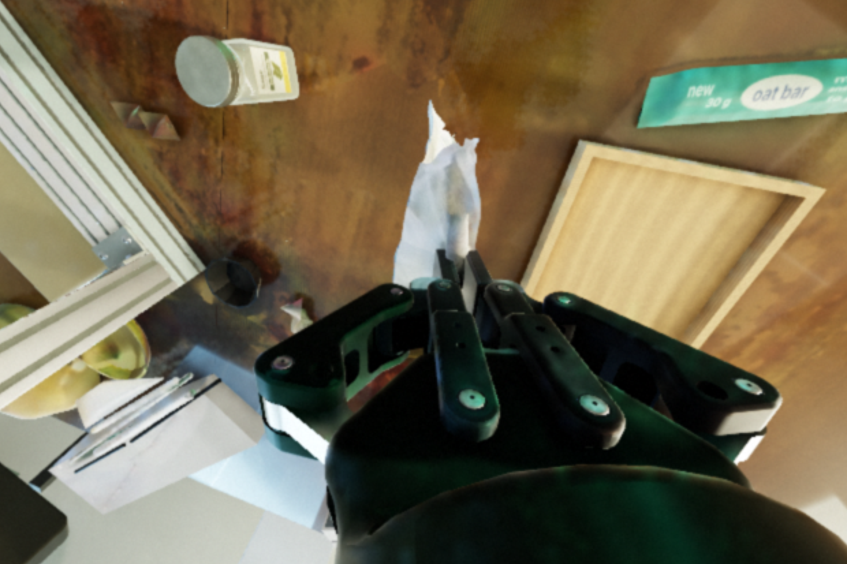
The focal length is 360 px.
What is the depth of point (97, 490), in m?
0.647
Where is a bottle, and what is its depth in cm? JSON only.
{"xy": [258, 83], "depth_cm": 27.5}
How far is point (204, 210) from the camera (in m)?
0.431
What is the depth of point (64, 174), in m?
0.390
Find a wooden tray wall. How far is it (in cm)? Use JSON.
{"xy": [570, 191], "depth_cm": 30.3}
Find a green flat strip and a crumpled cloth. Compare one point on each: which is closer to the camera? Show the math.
Green flat strip: pixel (805, 92), depth ≈ 25.1 cm
Crumpled cloth: pixel (429, 228), depth ≈ 16.6 cm
Comparison: 16.6 < 25.1
Closer to the camera: crumpled cloth
